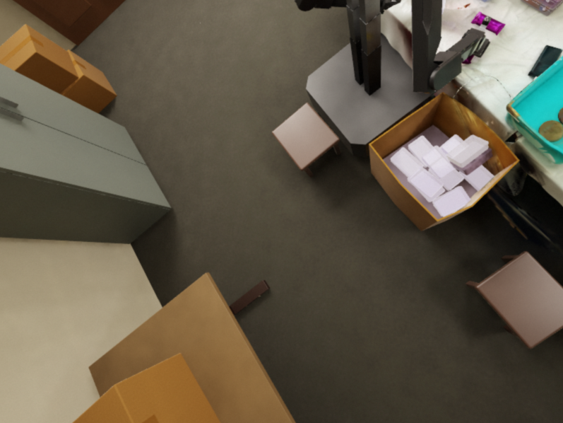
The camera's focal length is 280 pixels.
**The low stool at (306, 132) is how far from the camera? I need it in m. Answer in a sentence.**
In camera coordinates, the low stool at (306, 132) has a depth of 1.73 meters.

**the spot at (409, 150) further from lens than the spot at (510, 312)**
yes

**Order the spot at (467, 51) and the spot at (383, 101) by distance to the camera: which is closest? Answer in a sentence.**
The spot at (467, 51) and the spot at (383, 101) differ in depth, and the closer of them is the spot at (467, 51).

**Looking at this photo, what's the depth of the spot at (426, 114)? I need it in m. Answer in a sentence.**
In camera coordinates, the spot at (426, 114) has a depth of 1.39 meters.

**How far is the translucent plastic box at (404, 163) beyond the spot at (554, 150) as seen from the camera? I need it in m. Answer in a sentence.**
Subtracting the depth of the spot at (554, 150) from that of the translucent plastic box at (404, 163) gives 0.48 meters.

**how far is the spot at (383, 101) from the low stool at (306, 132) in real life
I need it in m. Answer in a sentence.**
From the low stool at (306, 132) to the spot at (383, 101) it is 0.49 meters.

